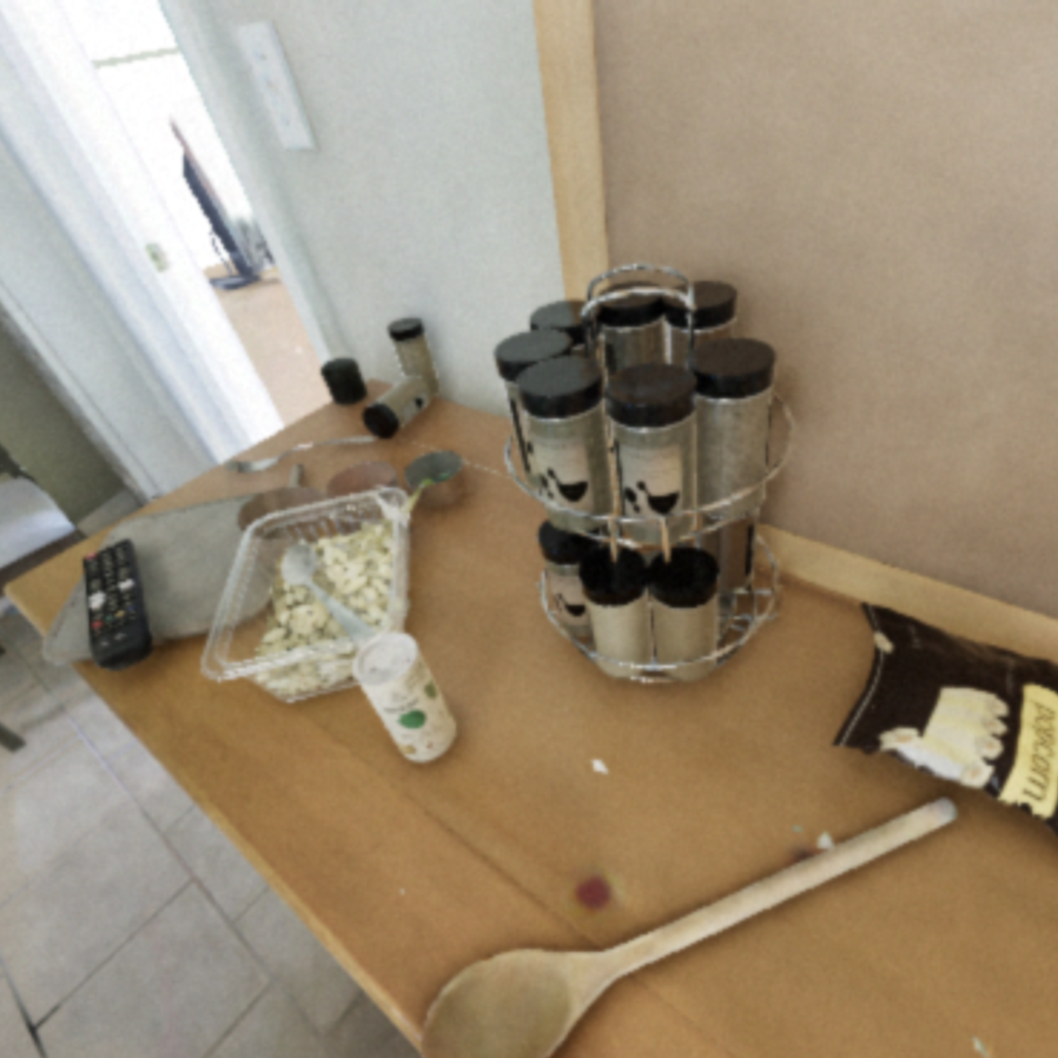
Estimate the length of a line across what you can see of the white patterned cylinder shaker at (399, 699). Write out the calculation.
Actual size ≈ 3.8 cm
Edges: (379, 710), (435, 682)
Size in the image = √((435 − 379)² + (710 − 682)²) = 63 px
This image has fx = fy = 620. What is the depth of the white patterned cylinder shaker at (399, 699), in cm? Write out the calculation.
Distance = focal length × actual size ÷ size in the image = 620 × 3.8 ÷ 63 = 37.4 cm
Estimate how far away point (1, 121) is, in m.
1.128
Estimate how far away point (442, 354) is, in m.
0.817
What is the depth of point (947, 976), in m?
0.306
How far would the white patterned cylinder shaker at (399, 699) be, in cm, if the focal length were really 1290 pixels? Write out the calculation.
Distance = focal length × actual size ÷ size in the image = 1290 × 3.8 ÷ 63 = 77.8 cm
